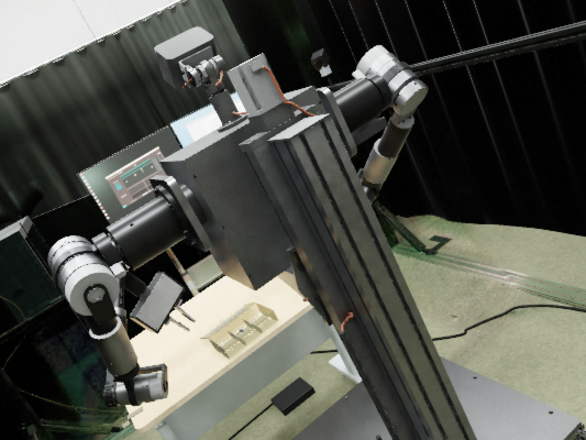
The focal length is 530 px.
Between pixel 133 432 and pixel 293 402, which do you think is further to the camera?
pixel 133 432

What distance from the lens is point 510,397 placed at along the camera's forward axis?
122.5 cm

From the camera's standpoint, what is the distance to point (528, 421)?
114.8cm

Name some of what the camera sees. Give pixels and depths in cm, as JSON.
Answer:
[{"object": "clear plastic organizer box", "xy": [221, 333], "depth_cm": 157.0}]

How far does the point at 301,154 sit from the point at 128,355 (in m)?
0.613

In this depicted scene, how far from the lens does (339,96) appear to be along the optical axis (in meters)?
1.129

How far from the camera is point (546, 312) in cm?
202.1

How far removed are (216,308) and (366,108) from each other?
97.3cm

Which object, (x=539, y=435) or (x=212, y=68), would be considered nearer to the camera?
(x=212, y=68)

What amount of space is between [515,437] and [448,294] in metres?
1.313

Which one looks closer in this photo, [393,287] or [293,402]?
[393,287]

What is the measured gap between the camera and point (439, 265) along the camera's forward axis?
266.0 centimetres

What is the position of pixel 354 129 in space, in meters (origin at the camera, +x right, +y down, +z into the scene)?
(0.132, -0.195, 1.150)

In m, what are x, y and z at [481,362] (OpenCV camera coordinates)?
(0.672, 0.510, 1.939)

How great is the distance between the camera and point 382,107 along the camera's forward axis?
116.4cm

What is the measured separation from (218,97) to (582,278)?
5.672ft

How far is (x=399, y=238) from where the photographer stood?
315.1 centimetres

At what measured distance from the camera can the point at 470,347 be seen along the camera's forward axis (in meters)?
2.038
